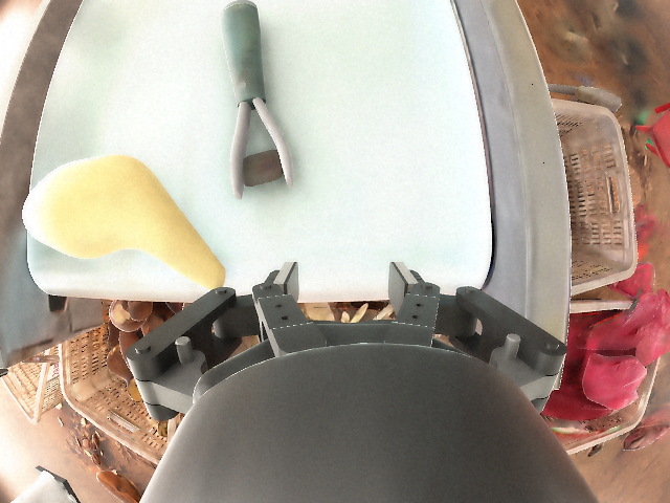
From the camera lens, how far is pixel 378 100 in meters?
0.226

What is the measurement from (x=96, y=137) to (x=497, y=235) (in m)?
0.392

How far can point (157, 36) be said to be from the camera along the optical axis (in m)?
0.231

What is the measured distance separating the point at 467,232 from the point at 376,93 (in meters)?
0.134

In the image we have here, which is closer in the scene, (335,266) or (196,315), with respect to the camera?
(196,315)

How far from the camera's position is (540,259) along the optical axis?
0.174m

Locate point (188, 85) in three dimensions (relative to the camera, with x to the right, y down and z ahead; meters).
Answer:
(-0.135, -0.153, 0.230)

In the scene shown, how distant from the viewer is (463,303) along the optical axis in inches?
4.53

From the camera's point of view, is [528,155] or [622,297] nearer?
[528,155]

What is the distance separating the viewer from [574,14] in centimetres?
67.1

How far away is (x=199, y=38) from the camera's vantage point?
0.752 feet

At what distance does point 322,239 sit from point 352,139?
0.081m

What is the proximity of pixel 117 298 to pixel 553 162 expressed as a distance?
0.412 m

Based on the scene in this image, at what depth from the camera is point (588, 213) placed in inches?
22.64

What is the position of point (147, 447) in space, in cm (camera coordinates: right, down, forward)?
(-43.4, 45.3, 50.6)

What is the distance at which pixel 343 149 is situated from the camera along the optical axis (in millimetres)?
227

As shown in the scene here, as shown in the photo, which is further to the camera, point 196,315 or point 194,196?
point 194,196
